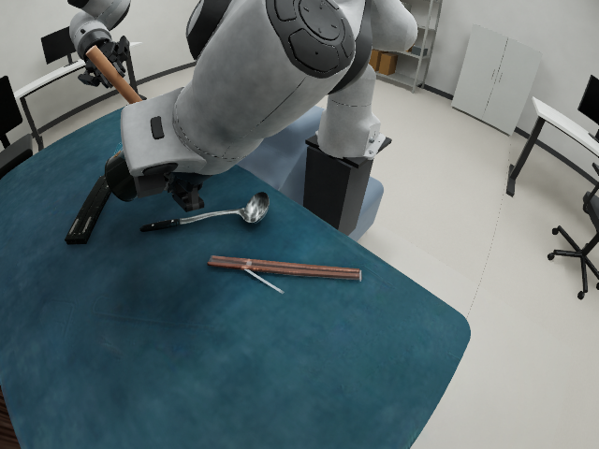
Between the wooden rolling pin @ (95, 56) and the long black slab @ (79, 234), the one that lies farther from the camera is the long black slab.
Measured from the camera, the closer of the brown chopsticks @ (311, 272) and the silver ladle @ (250, 215) is the brown chopsticks.
From where the picture was taken, the spot at (251, 244) is about forty-eight centimetres away.
The spot at (268, 92) appears at a camera distance of fourteen centimetres.
The nearer to the camera, of the spot at (533, 341) and the spot at (357, 338), is the spot at (357, 338).
